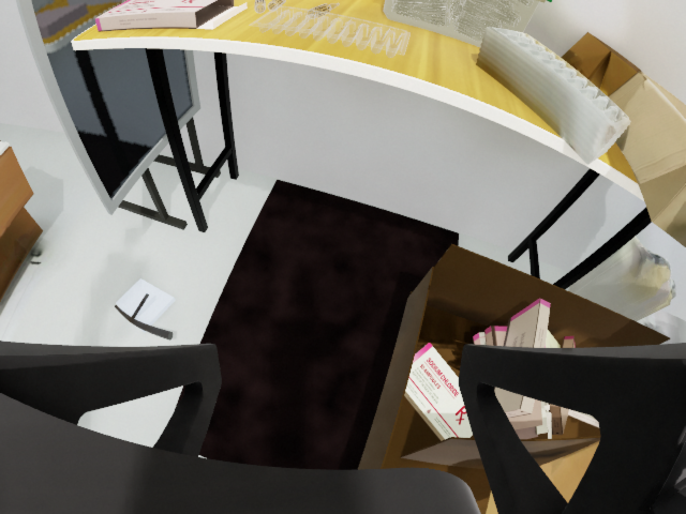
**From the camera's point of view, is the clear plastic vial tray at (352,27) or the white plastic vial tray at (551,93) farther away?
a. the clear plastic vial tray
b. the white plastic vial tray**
a.

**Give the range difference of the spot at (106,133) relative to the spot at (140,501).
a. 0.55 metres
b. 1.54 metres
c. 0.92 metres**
a.

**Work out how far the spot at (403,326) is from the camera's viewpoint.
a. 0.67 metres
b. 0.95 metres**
a.

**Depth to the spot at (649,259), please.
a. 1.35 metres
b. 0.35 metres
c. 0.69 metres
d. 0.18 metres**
c.

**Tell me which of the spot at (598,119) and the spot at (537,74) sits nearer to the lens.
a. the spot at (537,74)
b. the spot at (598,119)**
b.

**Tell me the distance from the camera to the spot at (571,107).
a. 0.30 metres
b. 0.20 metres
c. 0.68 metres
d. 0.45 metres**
a.

